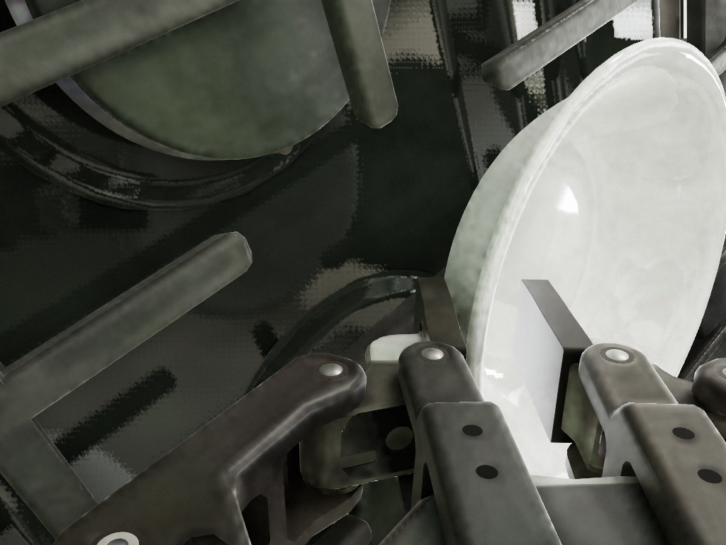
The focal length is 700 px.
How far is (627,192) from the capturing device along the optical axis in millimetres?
237

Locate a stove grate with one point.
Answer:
(40, 380)

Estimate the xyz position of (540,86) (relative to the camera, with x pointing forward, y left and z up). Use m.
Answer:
(0.280, -0.071, 0.075)

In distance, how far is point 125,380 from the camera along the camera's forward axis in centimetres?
21.0

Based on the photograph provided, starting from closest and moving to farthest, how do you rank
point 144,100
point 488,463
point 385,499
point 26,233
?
point 488,463, point 144,100, point 26,233, point 385,499

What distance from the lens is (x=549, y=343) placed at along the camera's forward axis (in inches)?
5.61

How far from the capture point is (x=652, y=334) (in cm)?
24.7

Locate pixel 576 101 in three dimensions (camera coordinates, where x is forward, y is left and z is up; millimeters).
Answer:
(154, -47, 38)

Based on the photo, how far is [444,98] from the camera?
273mm

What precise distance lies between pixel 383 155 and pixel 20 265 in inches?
5.14

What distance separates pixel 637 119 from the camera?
21.3 centimetres

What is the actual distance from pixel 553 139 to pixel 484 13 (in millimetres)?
124

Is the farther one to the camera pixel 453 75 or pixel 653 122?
pixel 453 75

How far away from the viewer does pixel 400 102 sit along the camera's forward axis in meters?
0.26

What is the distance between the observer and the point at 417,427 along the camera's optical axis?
0.349ft

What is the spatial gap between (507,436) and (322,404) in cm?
3.1

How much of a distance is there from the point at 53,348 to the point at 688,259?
8.12 inches

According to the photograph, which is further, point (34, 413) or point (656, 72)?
point (656, 72)
